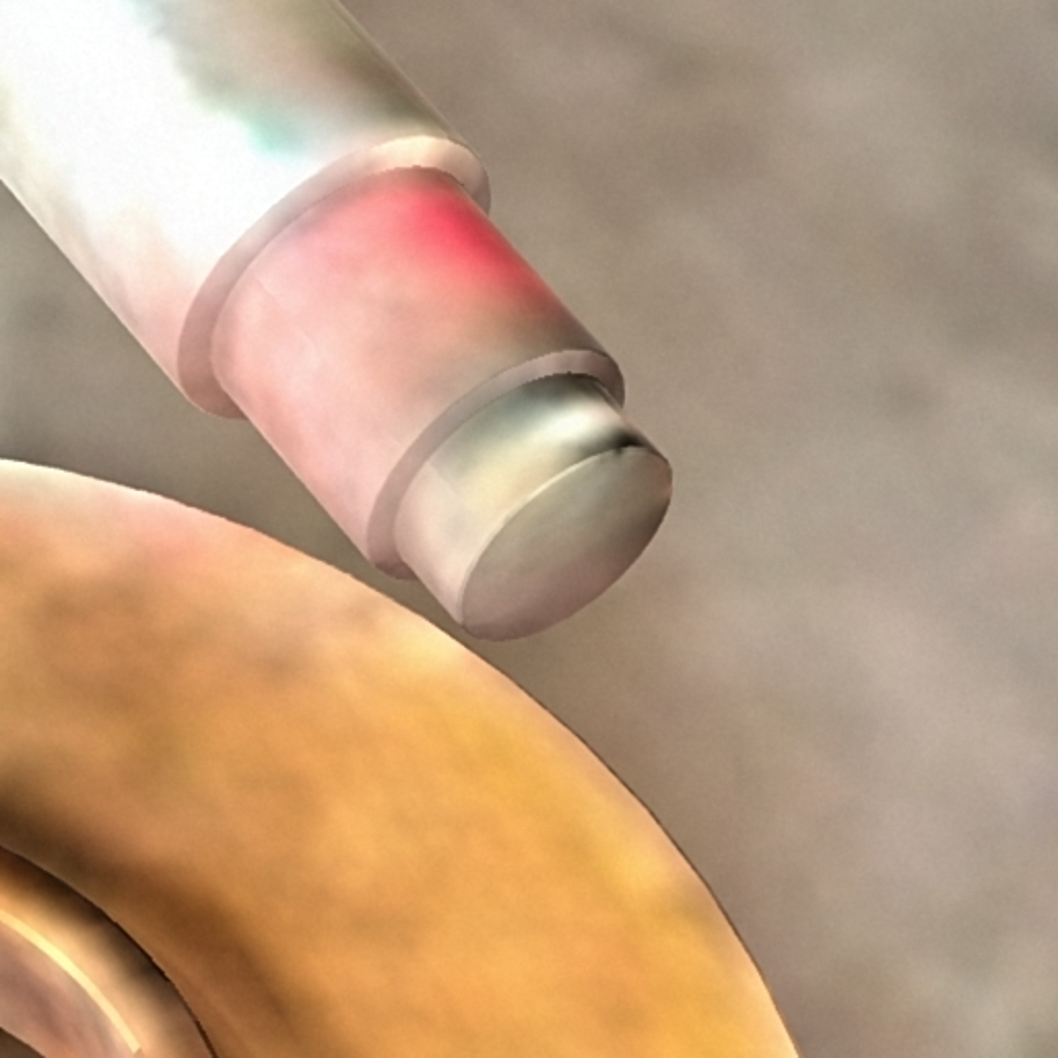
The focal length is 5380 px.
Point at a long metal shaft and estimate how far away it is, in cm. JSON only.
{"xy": [331, 186], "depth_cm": 49.0}
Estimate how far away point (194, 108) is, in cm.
49.2
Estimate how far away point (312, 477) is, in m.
0.49
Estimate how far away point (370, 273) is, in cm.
48.6
